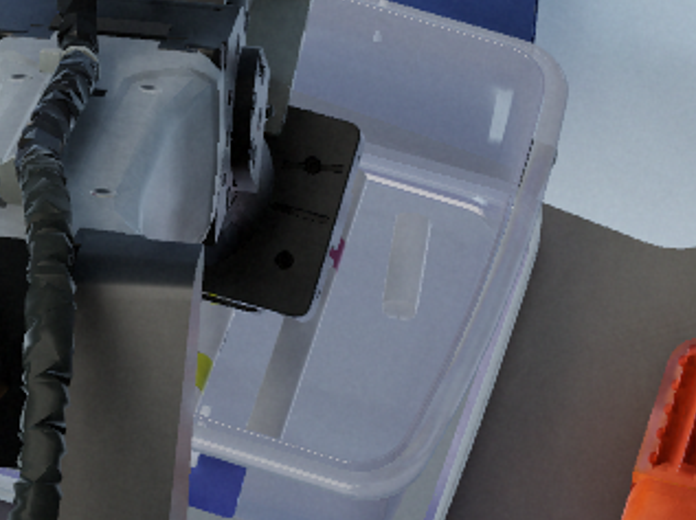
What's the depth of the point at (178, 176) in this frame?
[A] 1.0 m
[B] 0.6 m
A
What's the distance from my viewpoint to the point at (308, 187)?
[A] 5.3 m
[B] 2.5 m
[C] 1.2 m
C
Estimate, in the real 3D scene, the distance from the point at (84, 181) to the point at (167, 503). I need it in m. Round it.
0.1 m
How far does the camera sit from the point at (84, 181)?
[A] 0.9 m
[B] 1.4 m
A
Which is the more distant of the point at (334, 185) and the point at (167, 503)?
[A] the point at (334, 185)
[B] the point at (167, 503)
A
